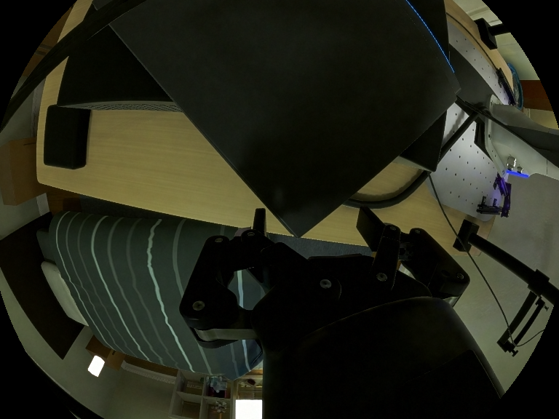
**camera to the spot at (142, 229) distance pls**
About 90.5 centimeters

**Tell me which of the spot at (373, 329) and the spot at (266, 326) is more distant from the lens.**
The spot at (266, 326)

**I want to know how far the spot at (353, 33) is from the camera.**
About 10.8 centimeters

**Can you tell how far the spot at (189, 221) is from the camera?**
About 98.5 centimeters

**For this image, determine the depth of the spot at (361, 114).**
About 13.1 centimeters

